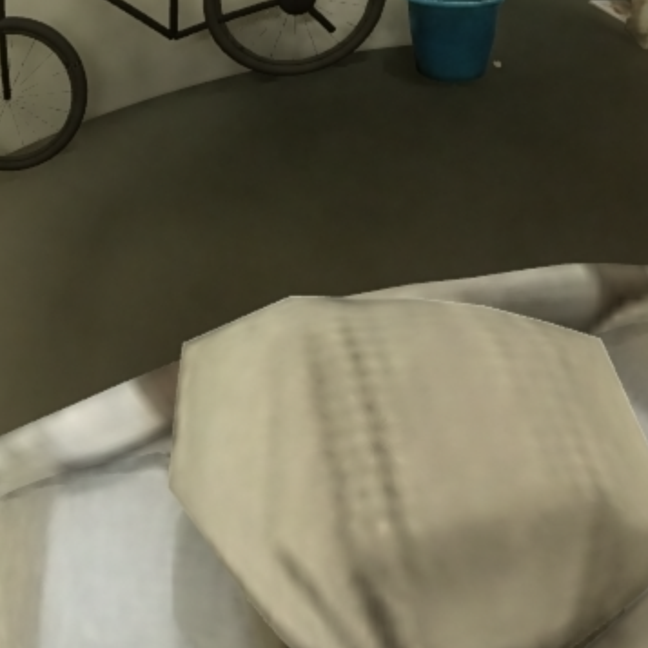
What distance separates point column 581, row 552 from the camera?
Answer: 82 millimeters
How big is the depth gap between point column 325, row 273 and point column 336, row 579?
Answer: 981 millimeters
dist point column 608, row 227 to point column 331, row 338?
Answer: 1139 millimeters
For this image, determine the depth of point column 621, row 164.
Answer: 1158 millimeters
How far back from the lens is point column 608, row 227?
Answer: 1029 millimeters
Tell me which of point column 147, row 521 and point column 331, row 338 is more distant from the lens.
Answer: Point column 147, row 521
So how far is point column 325, row 273 from point column 147, row 521?
Answer: 926 millimeters
